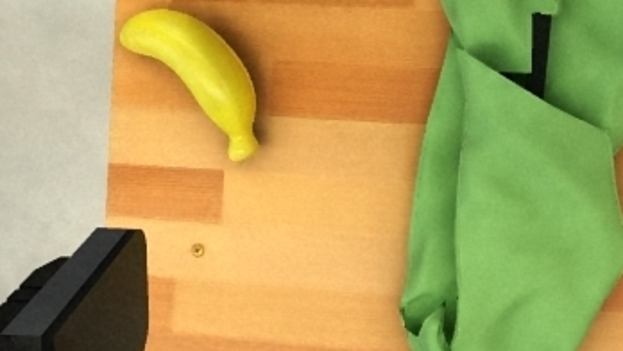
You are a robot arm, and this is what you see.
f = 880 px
Prompt: The gripper tips — how far from the yellow banana? Round it. Don't use digits.
Response: Thirty-one centimetres.

Prompt: How big is the gap between the gripper tips and the green cloth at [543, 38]? Round it. Don't use digits.
Response: Twenty-nine centimetres.

Prompt: How far does the arm still need to advance before the fingertips are even with the spot at [339, 231]? Round it. Don't use digits.
Response: Thirty centimetres.

Prompt: Measure how far the spot at [204, 305] sits above or below the gripper's centerline in the wrist view. Round it. Don't use digits.
Response: Sixteen centimetres down.

